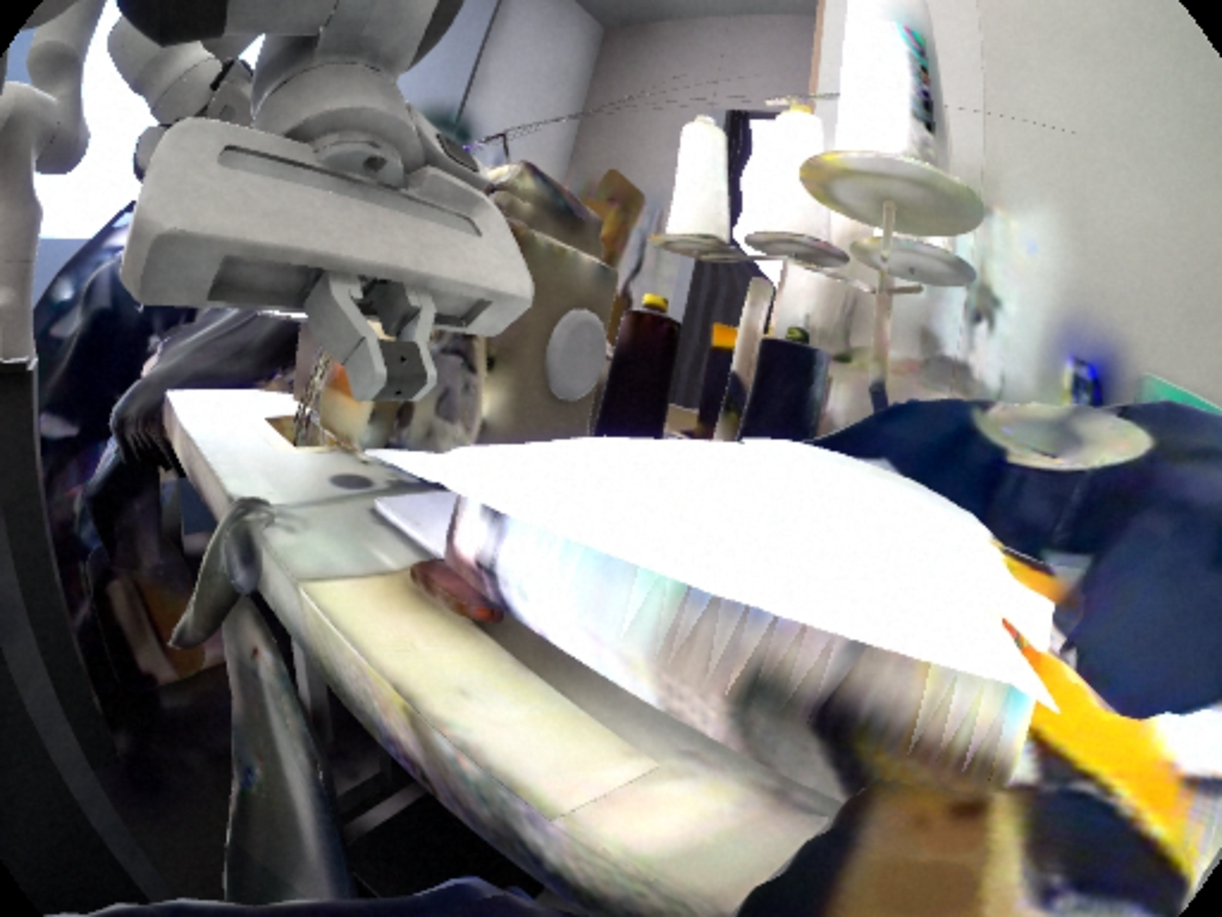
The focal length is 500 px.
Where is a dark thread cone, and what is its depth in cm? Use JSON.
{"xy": [655, 335], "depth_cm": 54.6}
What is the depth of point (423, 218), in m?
0.209
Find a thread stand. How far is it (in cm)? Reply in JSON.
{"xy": [846, 177], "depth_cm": 25.4}
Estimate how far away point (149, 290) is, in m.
0.107
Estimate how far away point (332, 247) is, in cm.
15.1
